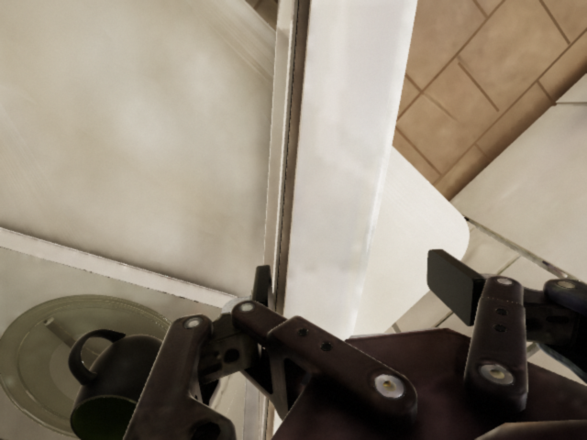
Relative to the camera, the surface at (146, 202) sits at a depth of 425 millimetres.
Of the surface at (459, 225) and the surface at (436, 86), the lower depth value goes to the surface at (459, 225).
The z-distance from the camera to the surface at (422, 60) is 1091 millimetres.
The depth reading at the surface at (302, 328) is 89 millimetres.
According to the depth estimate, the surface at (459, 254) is 504 millimetres from the camera.
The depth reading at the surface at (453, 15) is 1049 millimetres.
